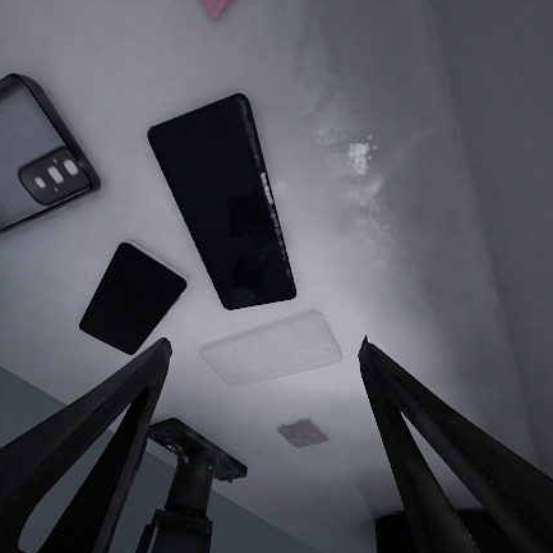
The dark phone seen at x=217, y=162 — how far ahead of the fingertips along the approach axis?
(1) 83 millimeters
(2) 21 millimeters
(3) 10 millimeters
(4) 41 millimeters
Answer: (1)
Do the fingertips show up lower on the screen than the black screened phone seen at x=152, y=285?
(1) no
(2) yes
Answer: (2)
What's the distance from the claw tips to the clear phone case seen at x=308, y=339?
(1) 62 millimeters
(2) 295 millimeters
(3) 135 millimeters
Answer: (3)
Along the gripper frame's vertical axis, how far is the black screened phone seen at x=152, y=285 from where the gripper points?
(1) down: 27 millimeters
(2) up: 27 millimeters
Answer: (1)
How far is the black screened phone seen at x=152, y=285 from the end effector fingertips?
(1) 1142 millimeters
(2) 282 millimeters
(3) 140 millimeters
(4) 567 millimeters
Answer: (3)
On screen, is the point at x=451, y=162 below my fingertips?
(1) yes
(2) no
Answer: (2)
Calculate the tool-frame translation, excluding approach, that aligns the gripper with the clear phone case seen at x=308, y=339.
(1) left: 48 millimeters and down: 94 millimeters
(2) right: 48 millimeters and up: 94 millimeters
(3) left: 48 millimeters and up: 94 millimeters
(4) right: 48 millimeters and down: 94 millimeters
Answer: (4)
